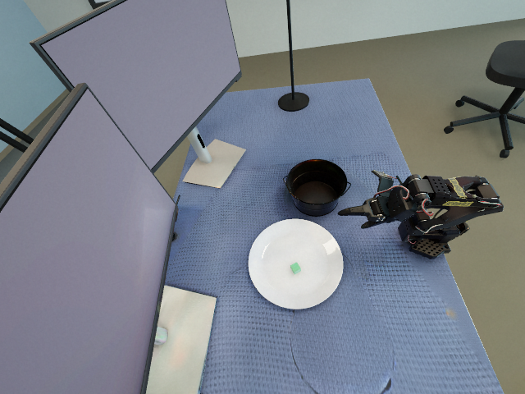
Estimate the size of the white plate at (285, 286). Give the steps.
Physical span: about 24.2 cm
Edges: (248, 264), (342, 264)
Span in the image = 342 - 248 = 94 px
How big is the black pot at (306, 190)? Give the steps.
Physical span: about 17.5 cm
Edges: (295, 206), (337, 165)
Span in the image = sqrt((337 - 295)^2 + (206 - 165)^2) = 59 px
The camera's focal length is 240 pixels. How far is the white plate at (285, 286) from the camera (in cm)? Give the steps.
Depth = focal length * physical span / span in the image = 240 * 24.2 / 94 = 61.8 cm
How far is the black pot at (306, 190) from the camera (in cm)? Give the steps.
Depth = focal length * physical span / span in the image = 240 * 17.5 / 59 = 71.2 cm
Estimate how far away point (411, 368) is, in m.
0.487
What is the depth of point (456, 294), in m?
0.552
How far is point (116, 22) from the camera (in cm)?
46.2
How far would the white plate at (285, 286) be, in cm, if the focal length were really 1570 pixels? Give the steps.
Depth = focal length * physical span / span in the image = 1570 * 24.2 / 94 = 404.2 cm
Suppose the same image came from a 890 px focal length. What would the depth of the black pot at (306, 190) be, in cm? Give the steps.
Depth = focal length * physical span / span in the image = 890 * 17.5 / 59 = 264.0 cm
